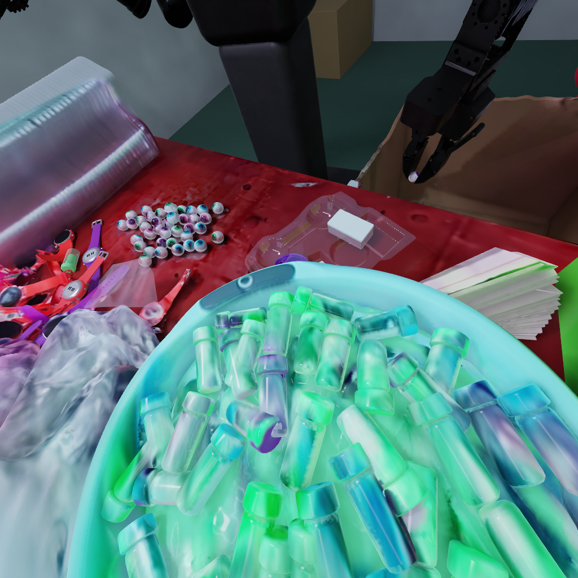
depth of the purple toy watch @ (93, 246)
Use a full sentence. -> The purple toy watch @ (93, 246) appears at a camera distance of 459 mm.
The point at (344, 439) vs the small cylindrical container @ (333, 546), which is nearer the lens? Use a full sentence. -> When the point at (344, 439) and the small cylindrical container @ (333, 546) are compared by distance to the camera, the closer is the small cylindrical container @ (333, 546).
what is distance between the small cylindrical container @ (333, 546) and the purple toy watch @ (93, 246)
Use a full sentence. -> The estimated distance from the purple toy watch @ (93, 246) to the small cylindrical container @ (333, 546) is 528 mm.
Which of the point at (178, 488) and the point at (0, 422) is at the front, depth-wise? Use a full sentence. -> Looking at the point at (178, 488) and the point at (0, 422), the camera sits closer to the point at (178, 488).
Camera-to-point at (330, 494) range? Use a full sentence. -> From the lens, the point at (330, 494) is about 132 mm away.
Give me the depth of the point at (104, 478). Use a full sentence. -> Along the camera's viewing axis, the point at (104, 478) is 180 mm out.
Depth of the point at (223, 315) from the viewer? Use a full sentence. -> The range from the camera to the point at (223, 315) is 212 mm.
